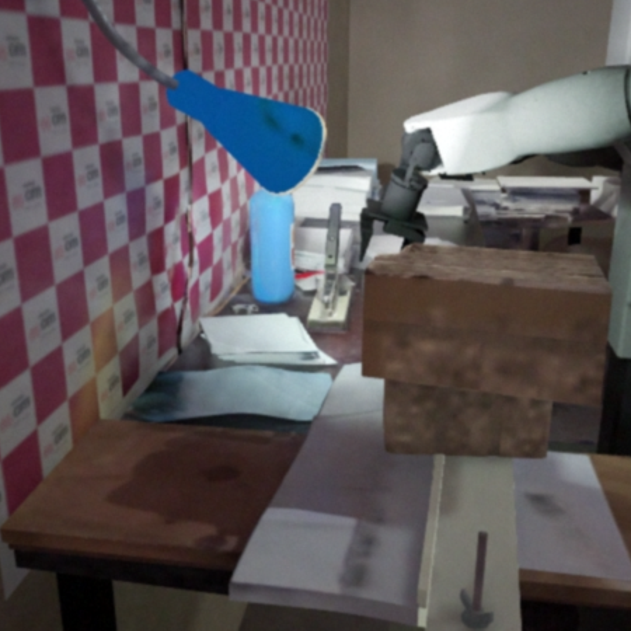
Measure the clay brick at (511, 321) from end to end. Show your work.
True size: about 18.4 cm
Edge pixels: (363, 306), (608, 332)
Size in pixels = sqrt((608 - 363)^2 + (332 - 306)^2) = 246 px
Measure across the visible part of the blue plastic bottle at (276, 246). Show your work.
True size: about 7.5 cm
Edge pixels: (251, 246), (294, 246)
Size in pixels = 294 - 251 = 43 px
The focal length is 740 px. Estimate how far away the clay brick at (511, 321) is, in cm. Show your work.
Depth = focal length * true size / size in pixels = 740 * 18.4 / 246 = 55.3 cm
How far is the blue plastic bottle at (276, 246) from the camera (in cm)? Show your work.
Depth = focal length * true size / size in pixels = 740 * 7.5 / 43 = 129.1 cm
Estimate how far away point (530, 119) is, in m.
1.022
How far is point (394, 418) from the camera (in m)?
0.664
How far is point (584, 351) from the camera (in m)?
0.554
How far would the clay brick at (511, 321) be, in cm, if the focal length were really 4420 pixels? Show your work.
Depth = focal length * true size / size in pixels = 4420 * 18.4 / 246 = 330.6 cm
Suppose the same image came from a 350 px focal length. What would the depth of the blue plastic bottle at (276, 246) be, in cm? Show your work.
Depth = focal length * true size / size in pixels = 350 * 7.5 / 43 = 61.0 cm
